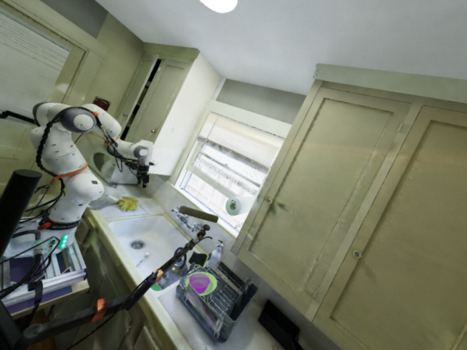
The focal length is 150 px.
Operator: Guess the length of the cabinet door at column 326, row 138. Use m.
Robot: 1.08 m
Operator: What is the distance between the cabinet door at column 326, row 138 and the window sash at column 198, row 172, measured point to point? Use m.
Robot: 1.25 m
